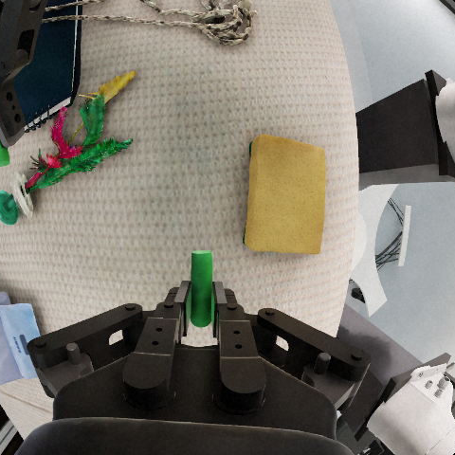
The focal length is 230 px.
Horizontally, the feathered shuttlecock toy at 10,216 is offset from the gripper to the left.
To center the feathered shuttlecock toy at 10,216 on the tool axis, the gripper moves 20.0 cm left and 5.3 cm up.
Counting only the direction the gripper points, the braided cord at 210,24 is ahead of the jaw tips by 5.8 cm.
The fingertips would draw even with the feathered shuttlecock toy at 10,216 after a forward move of 3.9 cm.
